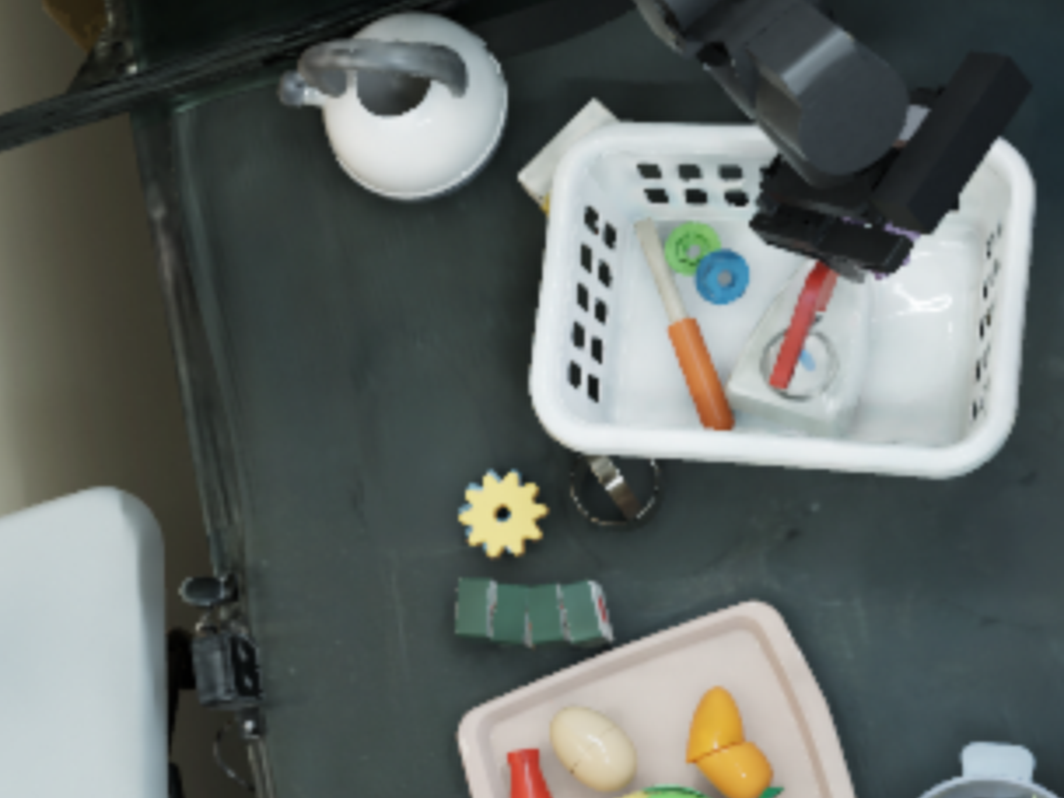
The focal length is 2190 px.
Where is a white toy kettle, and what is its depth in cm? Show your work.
Position in the image: (372, 92)
Endpoints: (338, 160), (475, 36)
Size in the image = √((475 − 338)² + (160 − 36)²) = 185 px
Physical size ≈ 12.0 cm
Distance = focal length × physical size ÷ size in the image = 2190 × 12.0 ÷ 185 = 142.1 cm
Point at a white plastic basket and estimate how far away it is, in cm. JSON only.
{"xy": [939, 295], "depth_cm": 134.6}
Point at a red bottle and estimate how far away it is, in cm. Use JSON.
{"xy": [533, 796], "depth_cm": 135.3}
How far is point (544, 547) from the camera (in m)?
1.407
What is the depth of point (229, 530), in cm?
148.0
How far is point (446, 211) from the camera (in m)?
1.464
